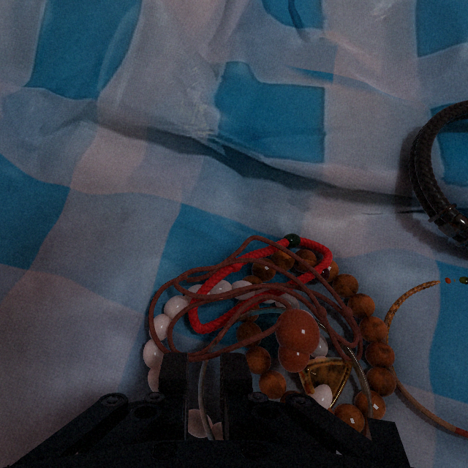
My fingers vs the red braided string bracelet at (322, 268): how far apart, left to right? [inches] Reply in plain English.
For the fingers to line up with the red braided string bracelet at (322, 268), the hand should shift 2.0 in to the right.

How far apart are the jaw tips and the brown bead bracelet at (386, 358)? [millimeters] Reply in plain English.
The separation between the fingertips and the brown bead bracelet at (386, 358) measures 72 mm.

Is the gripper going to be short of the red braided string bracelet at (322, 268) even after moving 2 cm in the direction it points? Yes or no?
Yes.

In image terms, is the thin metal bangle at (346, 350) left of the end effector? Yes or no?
No.

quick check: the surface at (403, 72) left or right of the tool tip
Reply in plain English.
Relative to the gripper, the surface at (403, 72) is on the right.

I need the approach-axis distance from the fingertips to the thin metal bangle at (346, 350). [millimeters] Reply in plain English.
Depth-wise, along the approach, the thin metal bangle at (346, 350) lies in front of the fingers by 22 mm.

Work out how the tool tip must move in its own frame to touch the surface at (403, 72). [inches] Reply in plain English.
In the end effector's frame, the offset from the fingertips to the surface at (403, 72) is 4.7 in to the right, 5.3 in up and 4.3 in forward.

